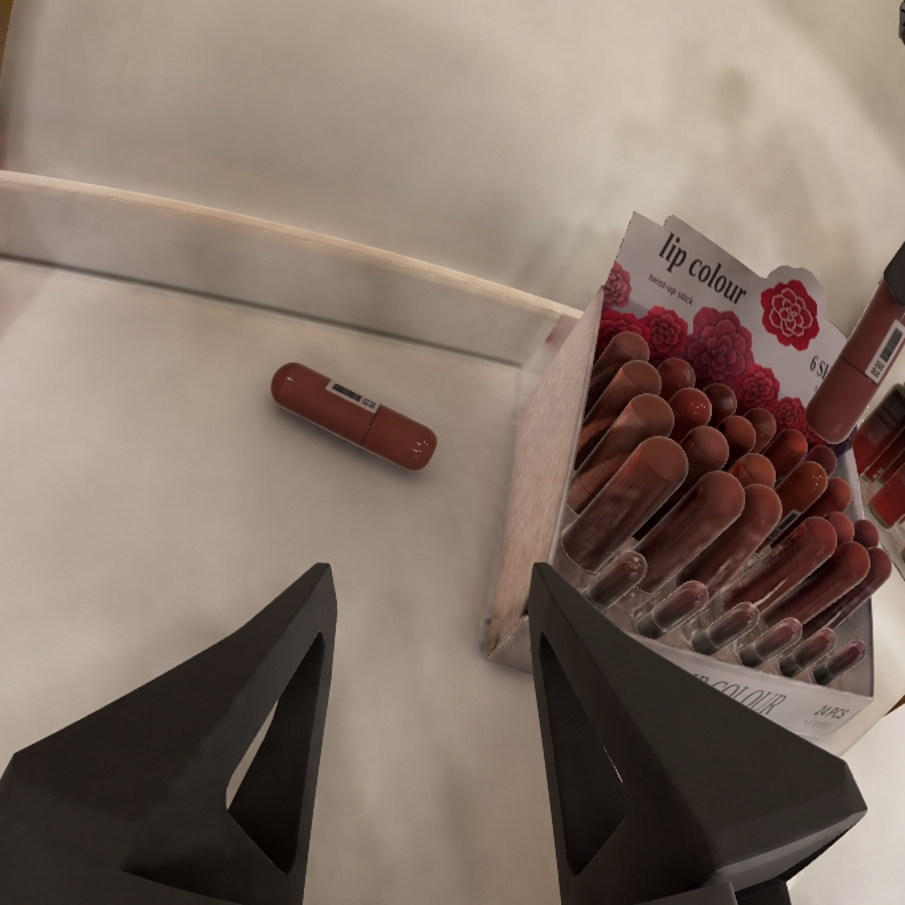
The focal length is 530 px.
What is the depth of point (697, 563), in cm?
20.1
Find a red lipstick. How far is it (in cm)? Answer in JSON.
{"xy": [785, 571], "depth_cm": 19.0}
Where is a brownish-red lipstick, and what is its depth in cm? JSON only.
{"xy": [700, 503], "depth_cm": 17.6}
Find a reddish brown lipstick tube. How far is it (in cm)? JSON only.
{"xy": [359, 423], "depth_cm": 22.2}
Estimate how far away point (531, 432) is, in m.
0.265
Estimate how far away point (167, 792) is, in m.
0.035
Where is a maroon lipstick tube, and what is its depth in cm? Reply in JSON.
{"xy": [877, 337], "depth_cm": 14.5}
